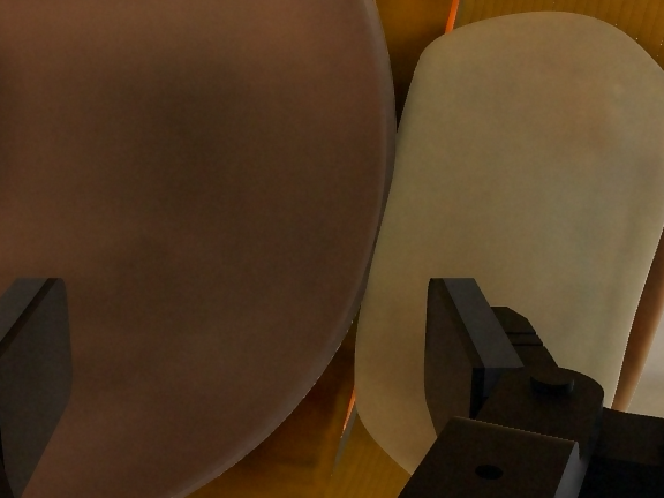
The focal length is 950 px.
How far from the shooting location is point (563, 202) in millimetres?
183

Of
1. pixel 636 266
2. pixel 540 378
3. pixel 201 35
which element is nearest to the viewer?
pixel 540 378

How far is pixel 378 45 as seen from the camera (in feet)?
0.67

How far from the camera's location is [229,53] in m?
0.22

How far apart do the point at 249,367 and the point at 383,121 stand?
73 millimetres

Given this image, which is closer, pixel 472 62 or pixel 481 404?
pixel 481 404

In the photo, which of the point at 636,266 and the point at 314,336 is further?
the point at 314,336

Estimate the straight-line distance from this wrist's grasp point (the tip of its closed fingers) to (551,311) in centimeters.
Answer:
6.5

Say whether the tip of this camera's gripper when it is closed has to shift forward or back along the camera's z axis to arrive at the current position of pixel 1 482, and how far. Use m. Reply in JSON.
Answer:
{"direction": "back", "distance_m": 0.074}

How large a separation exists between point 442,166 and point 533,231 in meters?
0.03

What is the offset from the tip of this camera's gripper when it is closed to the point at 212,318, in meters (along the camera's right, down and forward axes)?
(-0.017, 0.003, 0.087)

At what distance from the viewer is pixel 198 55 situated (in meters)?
0.22

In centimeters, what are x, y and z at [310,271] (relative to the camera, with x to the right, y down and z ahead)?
(-0.5, 0.6, 23.4)

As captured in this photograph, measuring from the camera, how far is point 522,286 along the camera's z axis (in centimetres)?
18.9

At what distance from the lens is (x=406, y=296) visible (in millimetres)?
210

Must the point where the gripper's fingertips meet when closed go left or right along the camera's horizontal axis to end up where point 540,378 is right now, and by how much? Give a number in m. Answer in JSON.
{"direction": "right", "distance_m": 0.038}

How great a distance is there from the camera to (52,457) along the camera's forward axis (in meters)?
0.24

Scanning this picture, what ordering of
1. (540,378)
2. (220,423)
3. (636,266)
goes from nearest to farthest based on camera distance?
(540,378), (636,266), (220,423)

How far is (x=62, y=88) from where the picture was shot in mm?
218

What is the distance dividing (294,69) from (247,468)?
0.12 meters

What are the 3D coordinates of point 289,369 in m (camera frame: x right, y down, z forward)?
(-0.010, 0.030, 0.234)

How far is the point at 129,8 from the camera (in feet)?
0.70

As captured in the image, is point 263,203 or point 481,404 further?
point 263,203

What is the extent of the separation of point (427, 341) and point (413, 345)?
5.3 centimetres

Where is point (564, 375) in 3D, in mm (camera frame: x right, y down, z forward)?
(27, 15, 113)

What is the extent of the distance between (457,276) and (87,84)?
0.10 metres
